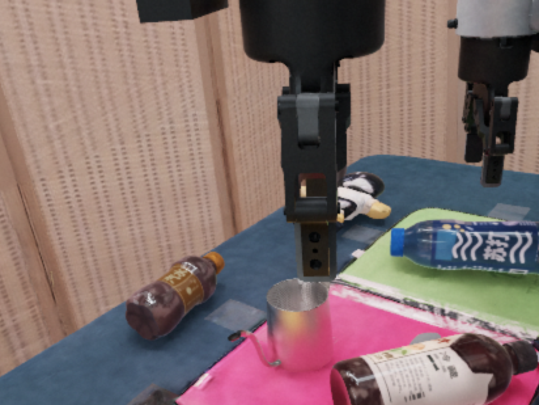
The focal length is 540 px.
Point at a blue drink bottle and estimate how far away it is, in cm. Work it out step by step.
Position in the image: (423, 247)
Edges: (482, 269), (483, 221)
Size in the image = √((483 − 482)² + (269 − 221)²) = 48 px
Real size ≈ 6.2 cm
Depth = focal length × real size ÷ size in the image = 540 × 6.2 ÷ 48 = 69.8 cm
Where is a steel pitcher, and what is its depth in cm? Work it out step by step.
Position in the image: (292, 320)
Edges: (280, 282), (280, 368)
Size in the image = 368 − 282 = 86 px
Real size ≈ 9.2 cm
Depth = focal length × real size ÷ size in the image = 540 × 9.2 ÷ 86 = 57.8 cm
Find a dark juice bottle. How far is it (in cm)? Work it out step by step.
Position in the image: (452, 365)
Edges: (333, 401), (515, 352)
Size in the image = √((515 − 333)² + (401 − 352)²) = 188 px
Real size ≈ 17.3 cm
Depth = focal length × real size ÷ size in the image = 540 × 17.3 ÷ 188 = 49.7 cm
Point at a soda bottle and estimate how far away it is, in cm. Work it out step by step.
Position in the image: (178, 291)
Edges: (158, 278), (187, 311)
Size in the image = √((187 − 158)² + (311 − 278)²) = 44 px
Real size ≈ 5.2 cm
Depth = focal length × real size ÷ size in the image = 540 × 5.2 ÷ 44 = 63.8 cm
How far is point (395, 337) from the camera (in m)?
0.611
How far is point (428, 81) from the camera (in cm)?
145.3
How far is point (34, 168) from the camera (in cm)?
102.8
